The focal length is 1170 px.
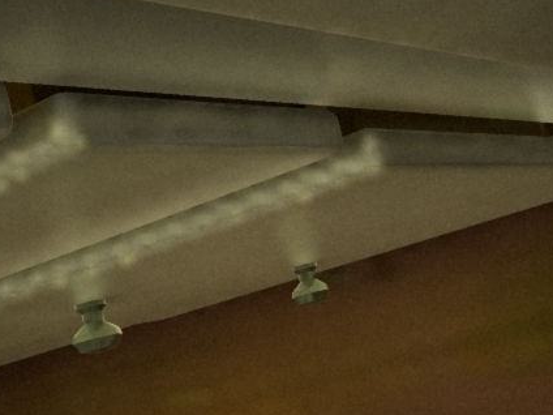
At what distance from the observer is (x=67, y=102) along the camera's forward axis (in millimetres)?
320

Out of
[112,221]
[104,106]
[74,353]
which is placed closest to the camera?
[104,106]

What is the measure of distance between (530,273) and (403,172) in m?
0.546

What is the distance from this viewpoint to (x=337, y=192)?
48.3 centimetres

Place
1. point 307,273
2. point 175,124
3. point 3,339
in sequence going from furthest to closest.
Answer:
point 307,273
point 3,339
point 175,124

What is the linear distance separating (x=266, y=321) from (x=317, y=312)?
6.2 centimetres

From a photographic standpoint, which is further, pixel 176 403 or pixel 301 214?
pixel 176 403

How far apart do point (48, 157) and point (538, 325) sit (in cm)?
73.1

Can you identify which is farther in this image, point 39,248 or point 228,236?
point 228,236

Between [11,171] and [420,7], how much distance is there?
5.03 inches

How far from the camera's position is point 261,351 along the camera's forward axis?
1161 mm

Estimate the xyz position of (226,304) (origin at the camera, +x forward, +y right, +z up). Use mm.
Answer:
(1186, -51, -99)

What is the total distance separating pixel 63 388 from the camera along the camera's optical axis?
4.356 feet

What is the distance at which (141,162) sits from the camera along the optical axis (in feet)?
1.174

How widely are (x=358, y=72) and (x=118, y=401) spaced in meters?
0.936

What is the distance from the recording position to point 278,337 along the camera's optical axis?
1.148 metres

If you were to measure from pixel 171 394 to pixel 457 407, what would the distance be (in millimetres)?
338

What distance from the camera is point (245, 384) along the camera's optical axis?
117.4cm

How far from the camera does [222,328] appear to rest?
1189mm

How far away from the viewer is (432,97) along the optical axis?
0.474 m

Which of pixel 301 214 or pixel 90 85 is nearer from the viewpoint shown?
pixel 90 85

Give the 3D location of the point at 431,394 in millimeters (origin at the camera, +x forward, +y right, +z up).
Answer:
(1050, 140, -170)

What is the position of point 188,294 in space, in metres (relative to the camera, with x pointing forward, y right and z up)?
(0.873, -0.066, -0.065)
